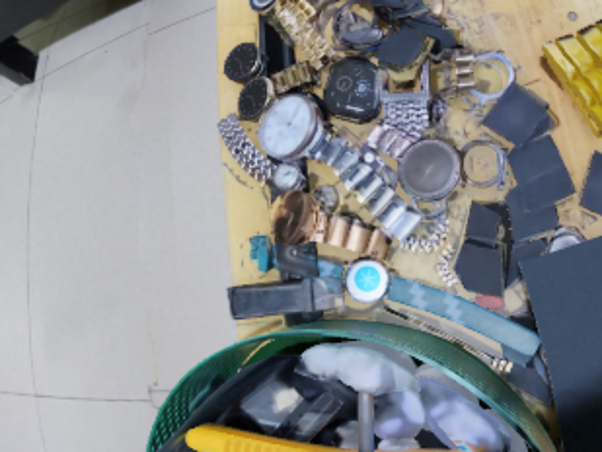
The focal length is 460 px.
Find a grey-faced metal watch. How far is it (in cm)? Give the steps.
Location: (433, 160)
Edges: (364, 143), (465, 183)
Span in the image = √((465 - 364)² + (183 - 143)²) = 109 px
Actual span ≈ 7.3 cm
Distance from the camera = focal length × actual span / span in the image = 460 × 7.3 / 109 = 30.8 cm
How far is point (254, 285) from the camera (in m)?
0.30
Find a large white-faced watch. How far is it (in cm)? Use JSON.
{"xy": [283, 141], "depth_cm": 30.7}
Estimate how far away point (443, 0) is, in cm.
32.9
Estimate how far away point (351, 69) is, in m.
0.33
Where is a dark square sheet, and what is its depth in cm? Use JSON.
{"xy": [521, 102], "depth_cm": 29.6}
